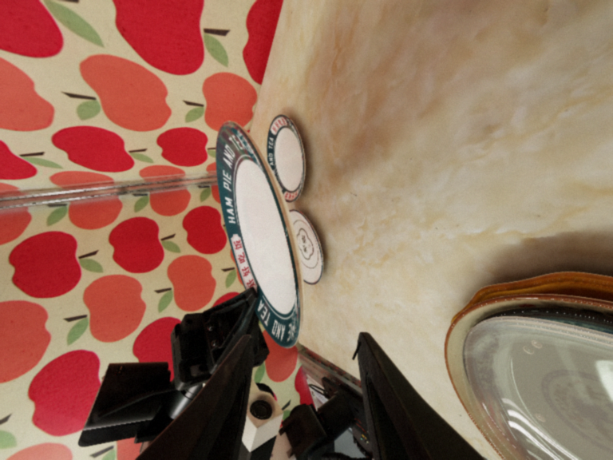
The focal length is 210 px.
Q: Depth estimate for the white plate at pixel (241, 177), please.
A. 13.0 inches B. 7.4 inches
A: B
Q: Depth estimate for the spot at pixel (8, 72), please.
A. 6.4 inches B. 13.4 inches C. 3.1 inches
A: B
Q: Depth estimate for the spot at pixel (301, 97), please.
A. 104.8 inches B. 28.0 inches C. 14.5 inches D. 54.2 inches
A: C
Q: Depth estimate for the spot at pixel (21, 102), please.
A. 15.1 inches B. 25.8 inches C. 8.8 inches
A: A
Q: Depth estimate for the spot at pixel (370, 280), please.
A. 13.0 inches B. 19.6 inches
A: A
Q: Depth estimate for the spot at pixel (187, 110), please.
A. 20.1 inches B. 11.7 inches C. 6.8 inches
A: A
